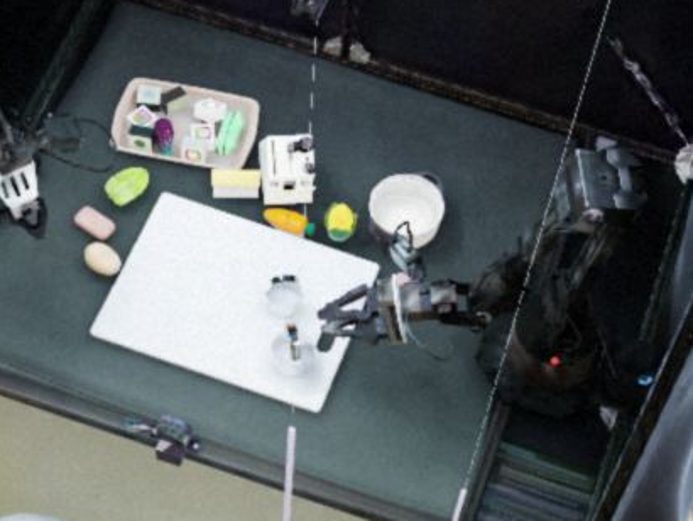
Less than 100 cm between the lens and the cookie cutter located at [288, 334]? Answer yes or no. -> No.
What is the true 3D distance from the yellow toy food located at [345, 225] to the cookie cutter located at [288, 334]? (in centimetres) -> Roughly 20 cm.
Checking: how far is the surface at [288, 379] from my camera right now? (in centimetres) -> Roughly 243 cm.
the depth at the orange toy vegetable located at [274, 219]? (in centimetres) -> Roughly 256 cm.
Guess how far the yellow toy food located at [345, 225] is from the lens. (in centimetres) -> Roughly 253 cm.
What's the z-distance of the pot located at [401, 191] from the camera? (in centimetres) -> Roughly 262 cm.
